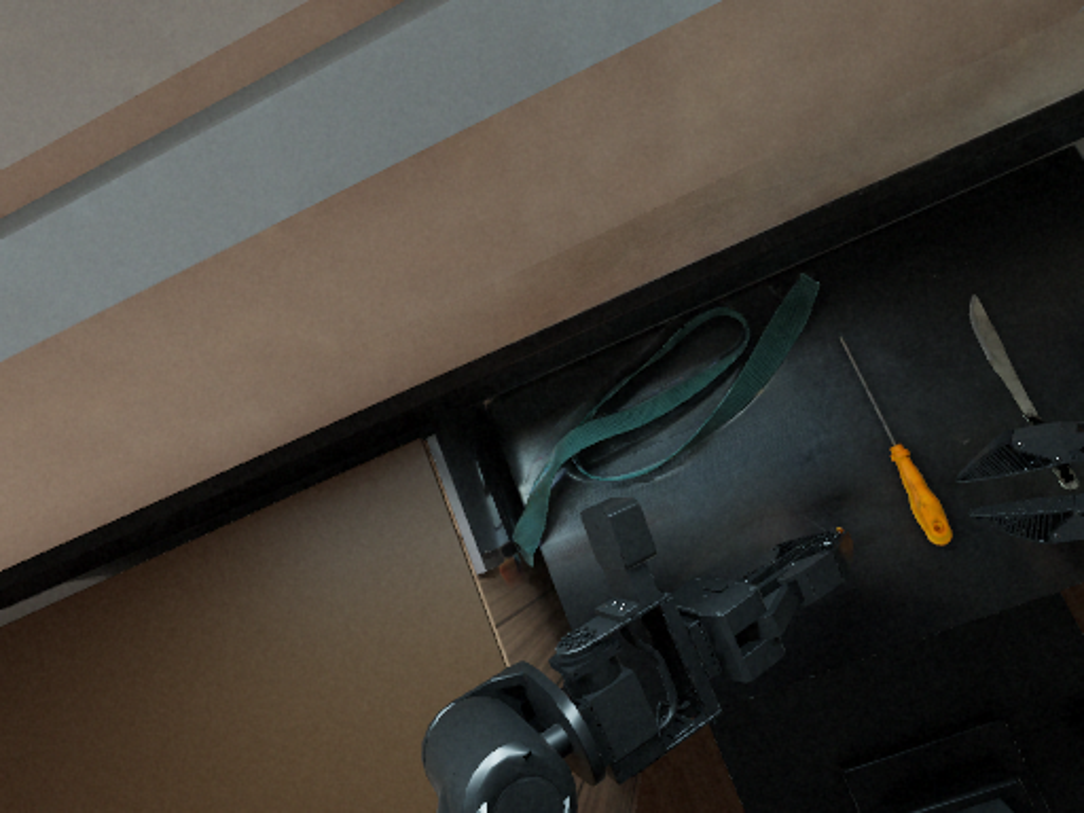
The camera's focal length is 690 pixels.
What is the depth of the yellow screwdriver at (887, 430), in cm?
66.9
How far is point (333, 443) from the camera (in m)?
0.720
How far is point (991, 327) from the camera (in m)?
0.692
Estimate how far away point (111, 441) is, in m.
0.548
